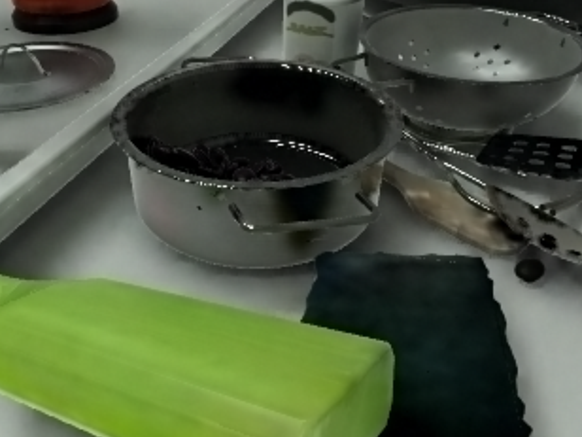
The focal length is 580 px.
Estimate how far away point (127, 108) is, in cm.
20.8
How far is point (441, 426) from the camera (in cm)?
12.4
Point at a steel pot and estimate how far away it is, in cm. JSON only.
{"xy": [233, 222], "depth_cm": 17.5}
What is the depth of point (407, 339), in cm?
14.5
